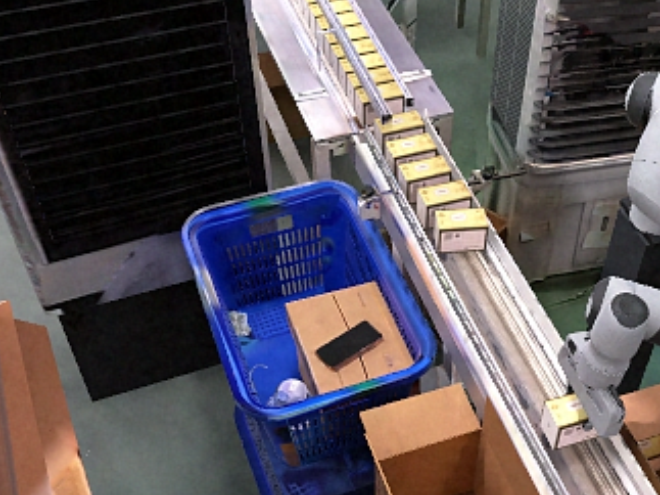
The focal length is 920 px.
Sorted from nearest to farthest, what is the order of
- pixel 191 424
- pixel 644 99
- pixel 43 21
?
pixel 644 99 < pixel 43 21 < pixel 191 424

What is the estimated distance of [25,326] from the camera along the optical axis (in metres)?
1.770

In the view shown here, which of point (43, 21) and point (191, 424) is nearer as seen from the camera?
point (43, 21)

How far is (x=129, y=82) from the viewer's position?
2282 millimetres

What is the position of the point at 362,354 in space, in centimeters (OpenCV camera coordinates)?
(8.3, 26.7, 226.2)

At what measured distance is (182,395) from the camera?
300.7 cm

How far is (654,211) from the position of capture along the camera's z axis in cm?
160.2

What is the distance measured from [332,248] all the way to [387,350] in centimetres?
50.9

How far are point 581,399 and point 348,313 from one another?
0.811 m

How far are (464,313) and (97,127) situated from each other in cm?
101.4

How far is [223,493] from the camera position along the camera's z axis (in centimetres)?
273.4

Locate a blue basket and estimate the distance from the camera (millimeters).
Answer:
(344, 258), 2676 millimeters

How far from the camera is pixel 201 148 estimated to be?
2.462 m

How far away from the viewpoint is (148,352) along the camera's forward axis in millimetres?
2926

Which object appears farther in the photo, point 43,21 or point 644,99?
point 43,21

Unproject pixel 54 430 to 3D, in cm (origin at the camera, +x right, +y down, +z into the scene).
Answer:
(-46.4, 31.4, 160.2)

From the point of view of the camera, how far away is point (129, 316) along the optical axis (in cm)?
280.0

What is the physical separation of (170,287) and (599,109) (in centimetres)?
138.7
